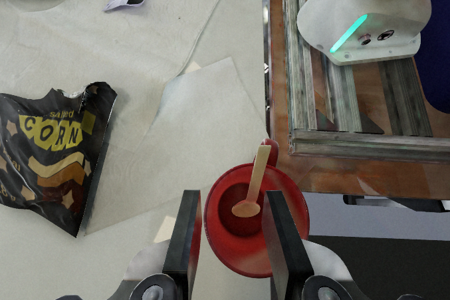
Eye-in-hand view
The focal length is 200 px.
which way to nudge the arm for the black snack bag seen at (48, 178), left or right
left
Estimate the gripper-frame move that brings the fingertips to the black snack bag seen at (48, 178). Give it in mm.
215 left, 82 down, 127 forward
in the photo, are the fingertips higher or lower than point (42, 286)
higher
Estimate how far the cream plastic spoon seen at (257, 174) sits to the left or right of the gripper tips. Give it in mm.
27 right
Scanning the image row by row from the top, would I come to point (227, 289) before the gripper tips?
no
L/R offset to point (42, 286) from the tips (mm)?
222 left
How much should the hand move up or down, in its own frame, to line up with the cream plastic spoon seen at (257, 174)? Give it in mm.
40 down
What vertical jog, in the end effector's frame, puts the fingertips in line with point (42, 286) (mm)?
200 down
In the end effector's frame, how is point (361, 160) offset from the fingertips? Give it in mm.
241 right, 124 down, 234 forward
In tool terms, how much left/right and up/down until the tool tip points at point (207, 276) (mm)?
23 left, 194 down
